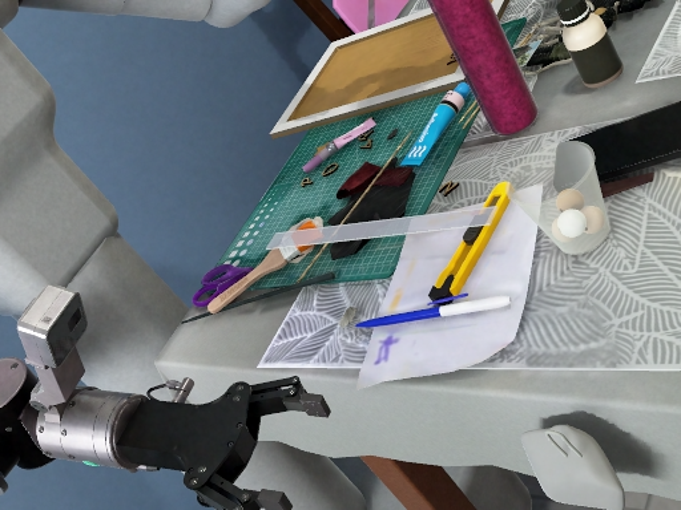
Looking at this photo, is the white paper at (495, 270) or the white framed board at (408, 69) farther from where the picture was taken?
The white framed board.

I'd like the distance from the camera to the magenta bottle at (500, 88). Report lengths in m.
0.913 meters.

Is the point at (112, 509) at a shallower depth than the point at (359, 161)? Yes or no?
No.

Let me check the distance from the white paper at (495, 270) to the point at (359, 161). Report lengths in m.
0.352 meters.

